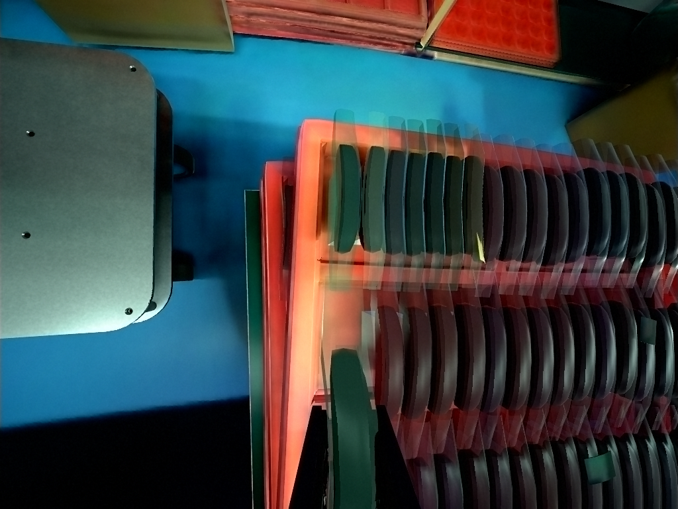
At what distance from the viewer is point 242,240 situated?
87.1cm

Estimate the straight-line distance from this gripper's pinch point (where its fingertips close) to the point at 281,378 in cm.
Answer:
19.8

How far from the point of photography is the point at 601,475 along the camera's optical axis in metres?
0.23

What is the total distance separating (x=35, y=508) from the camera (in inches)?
28.36

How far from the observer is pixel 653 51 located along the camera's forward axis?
1084mm

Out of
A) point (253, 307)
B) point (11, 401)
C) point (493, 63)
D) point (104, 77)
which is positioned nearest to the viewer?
point (253, 307)

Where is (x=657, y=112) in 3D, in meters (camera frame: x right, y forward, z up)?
(1.150, 0.977, 0.512)

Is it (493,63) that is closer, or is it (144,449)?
(144,449)

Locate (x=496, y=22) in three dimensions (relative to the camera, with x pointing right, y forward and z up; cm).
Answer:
(59.2, 101.5, 86.7)

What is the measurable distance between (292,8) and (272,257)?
854 millimetres

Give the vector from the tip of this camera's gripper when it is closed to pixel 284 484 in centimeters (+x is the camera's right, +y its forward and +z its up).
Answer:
(-4.8, 10.8, -11.0)

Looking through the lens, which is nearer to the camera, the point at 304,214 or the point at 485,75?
the point at 304,214

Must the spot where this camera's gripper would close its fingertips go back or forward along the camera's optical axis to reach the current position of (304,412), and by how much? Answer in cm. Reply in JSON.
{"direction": "forward", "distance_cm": 11.5}

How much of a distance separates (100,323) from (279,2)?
0.90m

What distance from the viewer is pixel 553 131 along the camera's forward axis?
1153mm

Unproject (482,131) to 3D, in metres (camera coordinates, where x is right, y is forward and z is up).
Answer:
(0.573, 1.082, 0.491)

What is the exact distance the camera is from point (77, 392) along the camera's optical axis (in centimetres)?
75.6

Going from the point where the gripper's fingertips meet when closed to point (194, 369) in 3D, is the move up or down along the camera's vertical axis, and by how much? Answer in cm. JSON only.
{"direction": "down", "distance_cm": 27.3}

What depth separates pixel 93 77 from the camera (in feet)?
1.62

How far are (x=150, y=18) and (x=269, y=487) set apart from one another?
1.05 m

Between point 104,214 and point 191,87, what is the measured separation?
23.99 inches

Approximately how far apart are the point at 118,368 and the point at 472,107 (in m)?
1.51

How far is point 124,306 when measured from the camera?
479 mm

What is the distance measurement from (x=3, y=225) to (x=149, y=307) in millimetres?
255

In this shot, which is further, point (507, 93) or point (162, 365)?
point (507, 93)

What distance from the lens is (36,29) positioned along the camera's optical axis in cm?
79.7

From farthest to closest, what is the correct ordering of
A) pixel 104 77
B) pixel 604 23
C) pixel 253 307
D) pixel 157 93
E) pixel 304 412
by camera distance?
1. pixel 604 23
2. pixel 157 93
3. pixel 104 77
4. pixel 253 307
5. pixel 304 412
